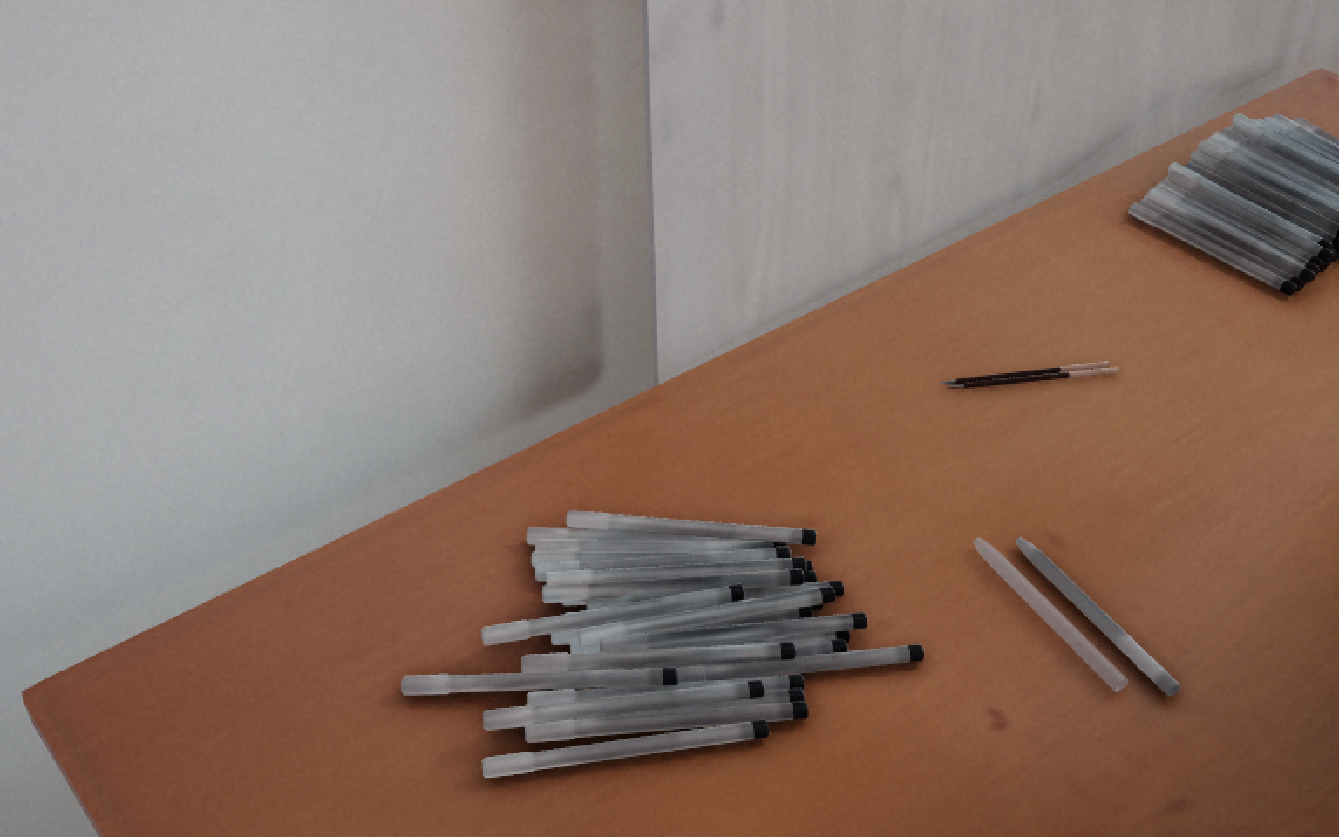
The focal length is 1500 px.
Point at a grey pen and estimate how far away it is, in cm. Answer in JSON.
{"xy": [614, 660], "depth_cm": 79.2}
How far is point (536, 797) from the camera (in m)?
0.745
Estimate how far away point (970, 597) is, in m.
0.853
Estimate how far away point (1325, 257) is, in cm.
109.3
